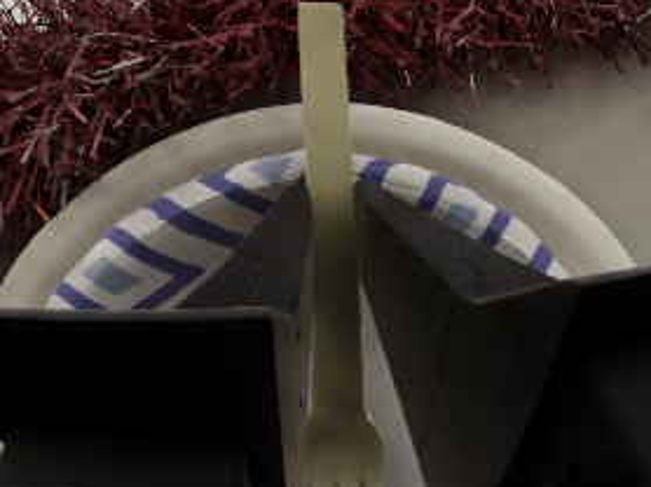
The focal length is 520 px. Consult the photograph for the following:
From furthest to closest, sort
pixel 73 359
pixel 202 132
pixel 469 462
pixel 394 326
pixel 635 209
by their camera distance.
pixel 635 209, pixel 202 132, pixel 394 326, pixel 469 462, pixel 73 359

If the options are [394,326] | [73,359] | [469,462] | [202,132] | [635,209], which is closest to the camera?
[73,359]

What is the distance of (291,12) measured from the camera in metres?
0.163

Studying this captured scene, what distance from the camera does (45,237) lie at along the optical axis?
136 millimetres

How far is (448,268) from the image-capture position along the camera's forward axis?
0.229 feet

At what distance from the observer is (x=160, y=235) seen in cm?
12.2

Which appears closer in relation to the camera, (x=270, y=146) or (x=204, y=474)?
(x=204, y=474)

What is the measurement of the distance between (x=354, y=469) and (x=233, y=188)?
7.8cm

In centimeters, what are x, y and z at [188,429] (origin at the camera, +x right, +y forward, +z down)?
(-1.2, 4.4, 1.7)

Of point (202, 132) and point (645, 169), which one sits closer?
point (202, 132)

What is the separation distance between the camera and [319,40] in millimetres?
107

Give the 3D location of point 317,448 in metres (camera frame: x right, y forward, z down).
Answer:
(-0.002, 0.125, 0.052)

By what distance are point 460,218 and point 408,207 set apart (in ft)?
0.143

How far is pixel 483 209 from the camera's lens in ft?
0.432

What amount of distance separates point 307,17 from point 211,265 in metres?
0.069

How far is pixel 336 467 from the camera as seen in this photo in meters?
0.128

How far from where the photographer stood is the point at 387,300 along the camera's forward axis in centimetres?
9.0

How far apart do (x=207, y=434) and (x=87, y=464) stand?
0.011 metres

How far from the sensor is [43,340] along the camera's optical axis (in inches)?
1.45

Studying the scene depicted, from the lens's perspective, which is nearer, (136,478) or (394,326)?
(136,478)

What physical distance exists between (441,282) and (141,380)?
0.041 meters

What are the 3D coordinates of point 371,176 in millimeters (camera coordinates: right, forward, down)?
(11, 130, -17)

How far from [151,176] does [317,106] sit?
6.4 centimetres
